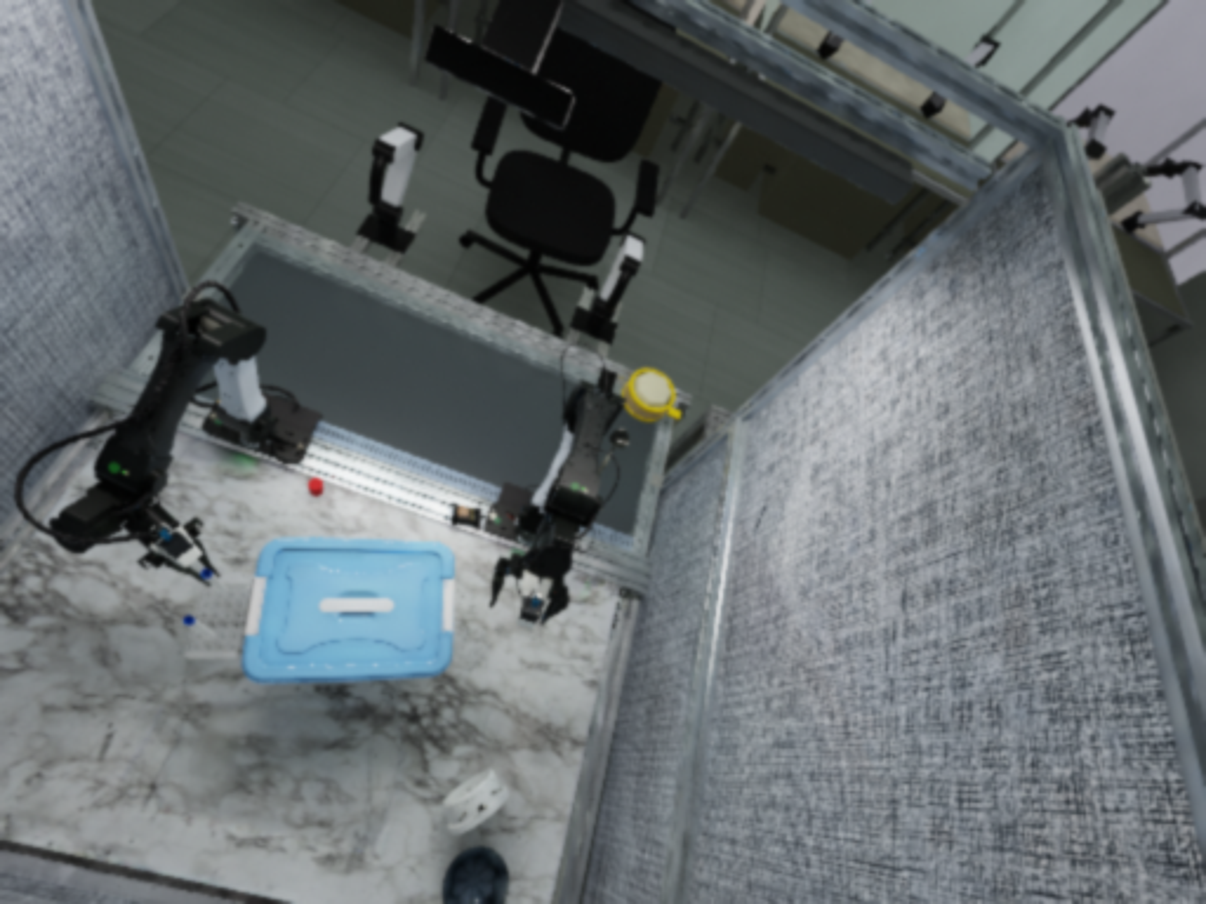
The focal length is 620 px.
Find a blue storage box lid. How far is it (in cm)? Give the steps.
Pixel: (302, 625)
Edge pixels: (347, 539), (347, 682)
Size in the image = 682 - 539 = 143 px
Real size ≈ 24.2 cm
Depth = focal length * real size / size in the image = 620 * 24.2 / 143 = 104.9 cm
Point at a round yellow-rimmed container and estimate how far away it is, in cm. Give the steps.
Pixel: (646, 399)
Edge pixels: (648, 370), (653, 421)
Size in the image = sqrt((653 - 648)^2 + (421 - 370)^2) = 51 px
Real size ≈ 13.8 cm
Depth = focal length * real size / size in the image = 620 * 13.8 / 51 = 167.8 cm
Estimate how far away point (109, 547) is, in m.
1.14
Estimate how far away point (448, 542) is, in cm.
135.4
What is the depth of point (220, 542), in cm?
120.1
